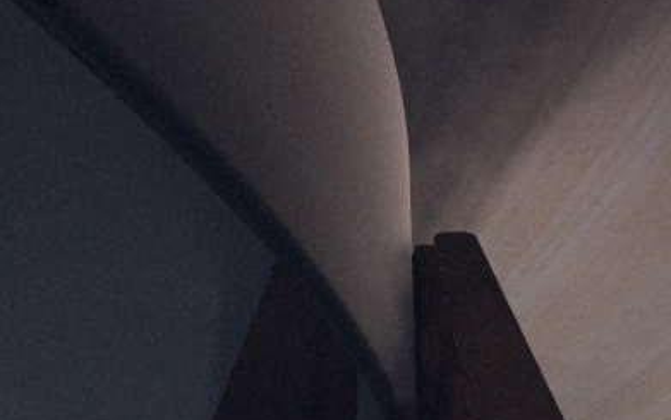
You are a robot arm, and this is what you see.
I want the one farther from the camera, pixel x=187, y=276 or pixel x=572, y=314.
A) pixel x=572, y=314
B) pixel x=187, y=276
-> A) pixel x=572, y=314
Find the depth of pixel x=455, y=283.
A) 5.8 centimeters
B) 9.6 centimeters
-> A) 5.8 centimeters
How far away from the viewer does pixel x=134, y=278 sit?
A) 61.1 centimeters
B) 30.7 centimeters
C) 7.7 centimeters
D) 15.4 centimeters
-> C) 7.7 centimeters
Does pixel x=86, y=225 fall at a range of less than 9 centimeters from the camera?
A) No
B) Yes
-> B) Yes
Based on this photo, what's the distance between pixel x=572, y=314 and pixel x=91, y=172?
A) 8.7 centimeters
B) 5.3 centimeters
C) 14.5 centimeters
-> A) 8.7 centimeters
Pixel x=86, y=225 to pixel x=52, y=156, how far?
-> 1.0 centimeters
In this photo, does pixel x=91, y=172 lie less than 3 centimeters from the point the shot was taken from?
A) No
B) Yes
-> A) No
